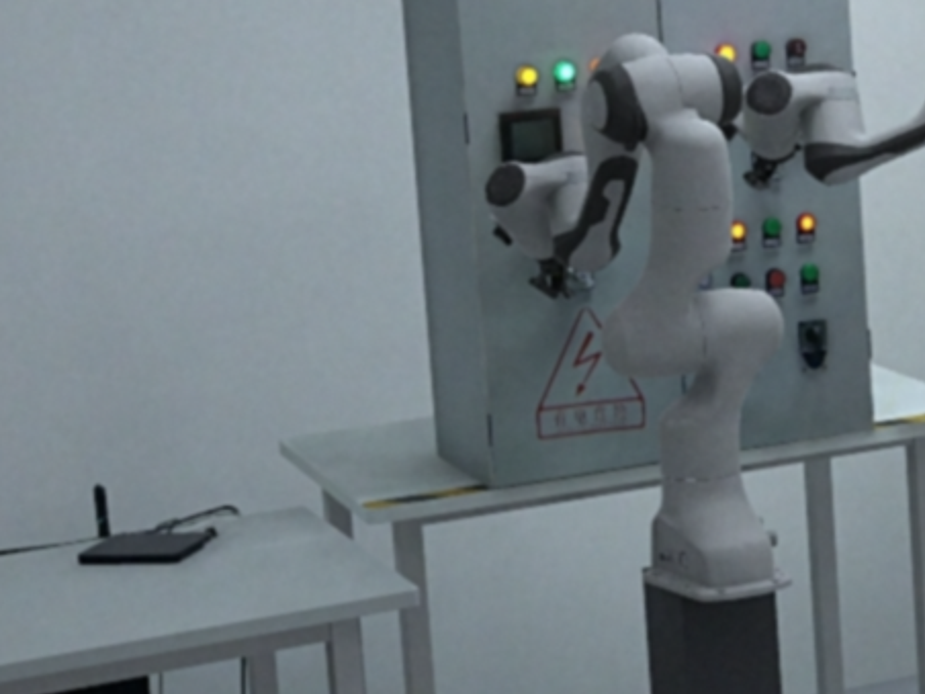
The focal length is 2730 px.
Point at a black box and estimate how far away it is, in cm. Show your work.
Pixel: (170, 543)
Opposite edges: (85, 548), (200, 548)
Size in pixels = 200 - 85 = 115 px
Actual size ~ 17.6 cm
Distance = focal length * actual size / size in pixels = 2730 * 17.6 / 115 = 417.8 cm
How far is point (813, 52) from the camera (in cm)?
446.2
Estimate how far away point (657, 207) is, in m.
3.66
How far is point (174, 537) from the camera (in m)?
4.25
